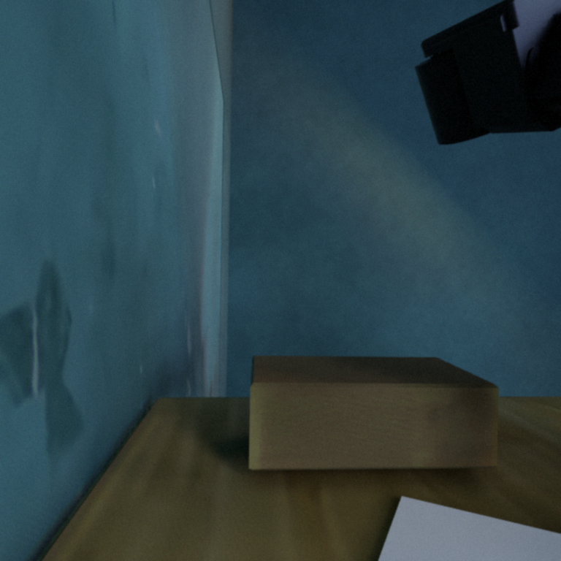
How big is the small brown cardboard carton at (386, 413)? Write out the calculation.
Actual size ≈ 14.8 cm
Endpoints: (249, 413), (497, 413)
Apparent size = 497 − 249 = 248 px
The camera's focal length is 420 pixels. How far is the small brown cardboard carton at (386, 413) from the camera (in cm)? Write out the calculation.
Distance from the camera = focal length × actual size ÷ apparent size = 420 × 14.8 ÷ 248 = 25.1 cm
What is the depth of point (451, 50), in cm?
40.2
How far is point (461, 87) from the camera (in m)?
0.41
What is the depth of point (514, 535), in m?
0.20
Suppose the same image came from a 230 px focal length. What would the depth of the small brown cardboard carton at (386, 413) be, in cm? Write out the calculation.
Distance from the camera = focal length × actual size ÷ apparent size = 230 × 14.8 ÷ 248 = 13.7 cm
